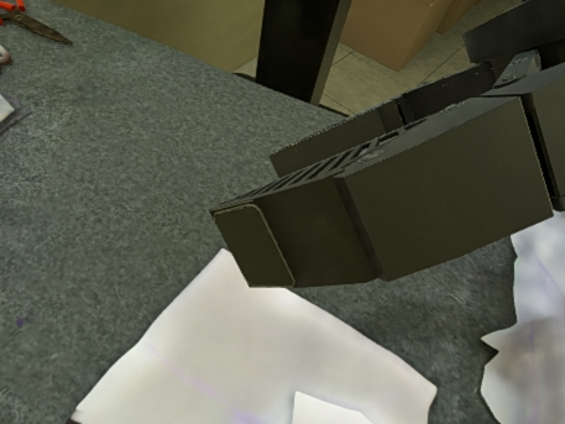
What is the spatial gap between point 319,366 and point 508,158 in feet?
0.951

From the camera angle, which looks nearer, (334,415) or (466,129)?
(466,129)

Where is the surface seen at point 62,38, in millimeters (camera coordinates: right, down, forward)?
(-329, -256, 521)

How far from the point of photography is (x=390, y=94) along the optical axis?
1.868 metres

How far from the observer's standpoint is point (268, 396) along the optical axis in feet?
0.978

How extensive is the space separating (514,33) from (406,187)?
8.6cm

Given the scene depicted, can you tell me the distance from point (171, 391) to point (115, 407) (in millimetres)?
44

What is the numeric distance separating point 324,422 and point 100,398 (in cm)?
18.3

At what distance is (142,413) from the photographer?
0.903ft

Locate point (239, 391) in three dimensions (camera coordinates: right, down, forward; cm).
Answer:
(-3.8, 15.2, 29.7)

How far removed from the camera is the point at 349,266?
8.1 cm

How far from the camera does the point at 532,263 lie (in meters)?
0.412

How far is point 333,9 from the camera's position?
0.697 m

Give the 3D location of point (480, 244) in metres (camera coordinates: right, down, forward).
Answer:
(0.039, 0.006, 0.073)

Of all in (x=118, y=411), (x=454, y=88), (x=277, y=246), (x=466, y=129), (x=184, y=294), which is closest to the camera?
(x=466, y=129)

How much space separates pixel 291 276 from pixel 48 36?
0.620 metres

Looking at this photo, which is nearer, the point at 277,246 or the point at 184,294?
the point at 277,246

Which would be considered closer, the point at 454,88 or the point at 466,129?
the point at 466,129

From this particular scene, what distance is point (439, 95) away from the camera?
0.572ft

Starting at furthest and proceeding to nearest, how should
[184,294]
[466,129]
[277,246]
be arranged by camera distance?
[184,294] → [277,246] → [466,129]

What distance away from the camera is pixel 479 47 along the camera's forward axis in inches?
5.76

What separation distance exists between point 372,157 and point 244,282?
11.65 inches

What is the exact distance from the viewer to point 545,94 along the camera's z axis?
0.222 ft
